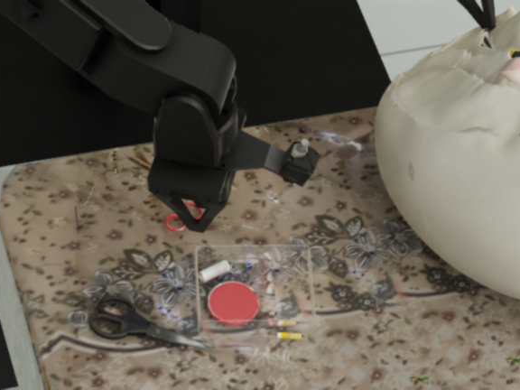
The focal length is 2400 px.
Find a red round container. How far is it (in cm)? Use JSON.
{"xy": [231, 295], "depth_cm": 215.6}
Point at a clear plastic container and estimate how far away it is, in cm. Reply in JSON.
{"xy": [283, 281], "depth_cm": 217.9}
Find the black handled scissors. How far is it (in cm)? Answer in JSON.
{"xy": [131, 323], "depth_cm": 212.6}
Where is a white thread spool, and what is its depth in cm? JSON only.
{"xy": [208, 276], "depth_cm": 216.4}
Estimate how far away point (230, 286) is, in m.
2.162
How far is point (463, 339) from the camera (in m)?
2.158
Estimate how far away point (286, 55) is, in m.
2.977
